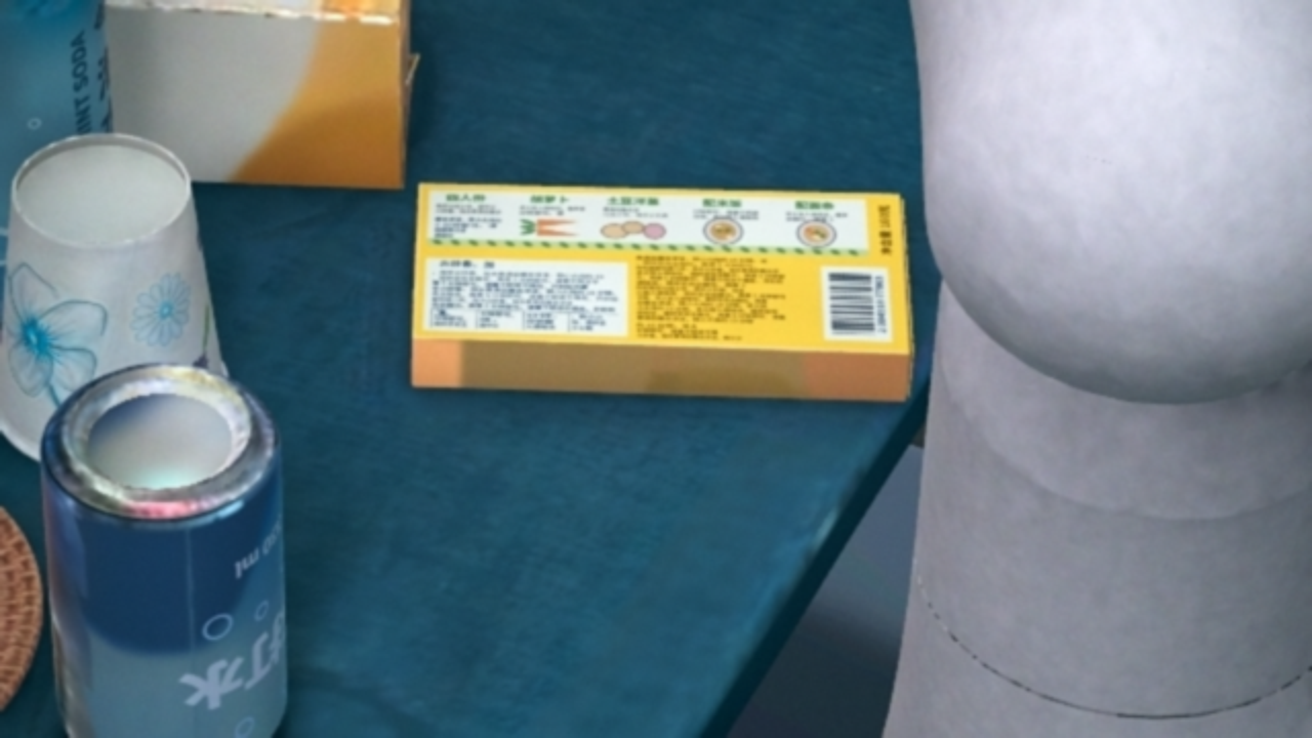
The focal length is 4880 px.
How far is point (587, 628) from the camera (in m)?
1.426
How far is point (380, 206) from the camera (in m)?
1.568
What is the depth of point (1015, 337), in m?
1.031
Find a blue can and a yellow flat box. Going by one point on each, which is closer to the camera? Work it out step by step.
Blue can: pixel (167, 464), depth: about 131.1 cm
Yellow flat box: pixel (771, 263), depth: about 152.0 cm
Depths: 131.1 < 152.0
Answer: blue can
